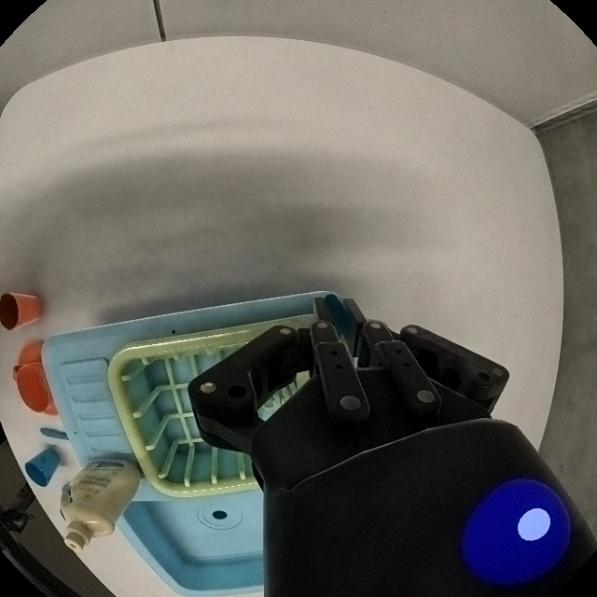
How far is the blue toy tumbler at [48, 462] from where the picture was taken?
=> The estimated depth of the blue toy tumbler at [48, 462] from the camera is 19.7 centimetres.
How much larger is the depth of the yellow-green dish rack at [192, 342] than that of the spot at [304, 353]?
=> The offset in depth of the yellow-green dish rack at [192, 342] relative to the spot at [304, 353] is 5.0 centimetres.
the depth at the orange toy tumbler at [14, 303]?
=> The estimated depth of the orange toy tumbler at [14, 303] from the camera is 19.1 centimetres.
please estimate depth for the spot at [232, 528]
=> The z-distance from the camera to the spot at [232, 528] is 25.4 centimetres.
